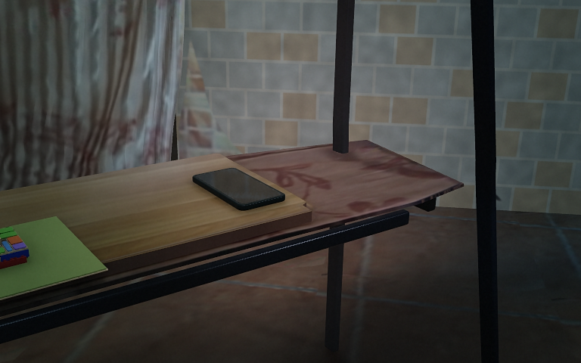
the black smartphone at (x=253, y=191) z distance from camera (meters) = 0.98
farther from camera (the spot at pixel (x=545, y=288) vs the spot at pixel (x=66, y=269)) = spot at pixel (x=545, y=288)
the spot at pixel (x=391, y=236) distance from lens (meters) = 2.02
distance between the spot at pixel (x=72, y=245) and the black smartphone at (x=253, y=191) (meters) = 0.29
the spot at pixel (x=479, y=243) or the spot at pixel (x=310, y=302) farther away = spot at pixel (x=310, y=302)
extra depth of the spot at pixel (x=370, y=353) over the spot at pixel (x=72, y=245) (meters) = 0.62
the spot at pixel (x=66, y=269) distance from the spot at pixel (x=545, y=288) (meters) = 1.37
